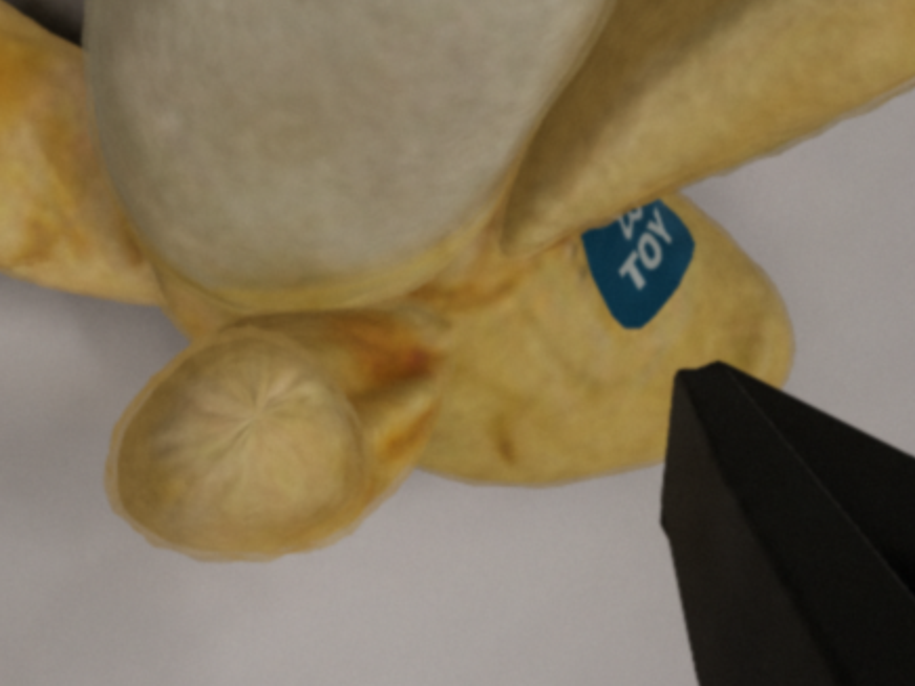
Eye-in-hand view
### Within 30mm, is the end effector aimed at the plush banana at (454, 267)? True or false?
true

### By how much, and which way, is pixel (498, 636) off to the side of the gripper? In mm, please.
Roughly 24mm to the right for pixel (498, 636).

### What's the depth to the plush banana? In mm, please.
102mm.

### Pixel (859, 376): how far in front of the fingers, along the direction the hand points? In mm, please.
Approx. 105mm.

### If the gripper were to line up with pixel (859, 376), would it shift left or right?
From what I can see, right.

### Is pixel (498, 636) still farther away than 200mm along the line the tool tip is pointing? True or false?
false

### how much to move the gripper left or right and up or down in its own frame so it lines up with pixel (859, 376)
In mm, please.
It's 85mm to the right and 46mm down.

